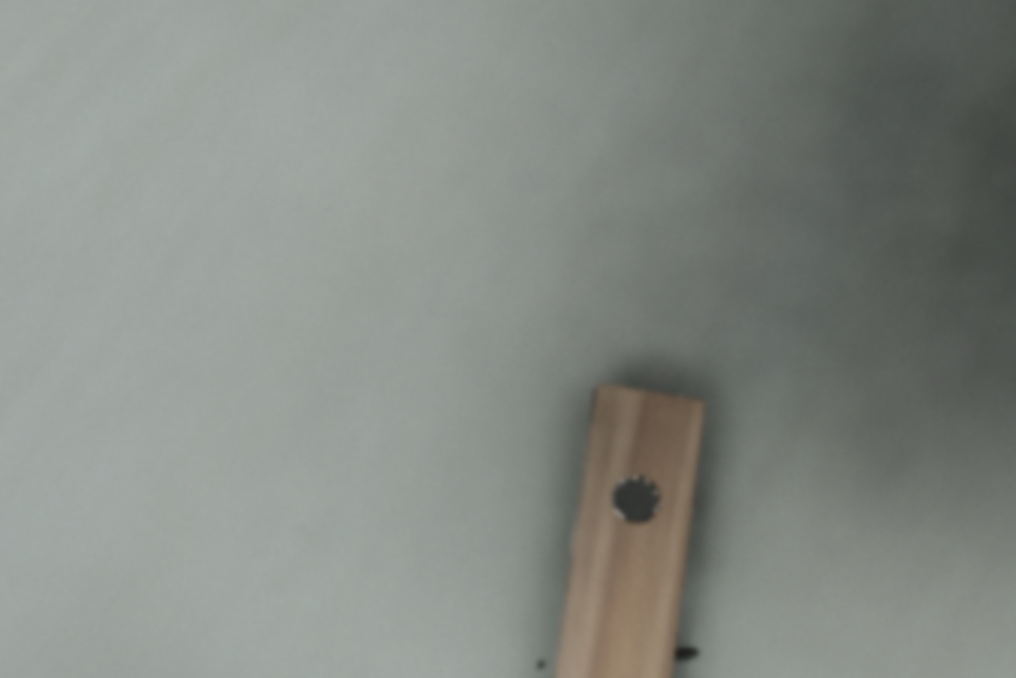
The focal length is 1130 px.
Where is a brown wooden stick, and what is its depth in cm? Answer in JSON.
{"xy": [601, 664], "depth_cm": 17.5}
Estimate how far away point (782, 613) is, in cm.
18.4
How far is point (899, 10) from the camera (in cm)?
20.9
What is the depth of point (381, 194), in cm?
19.9
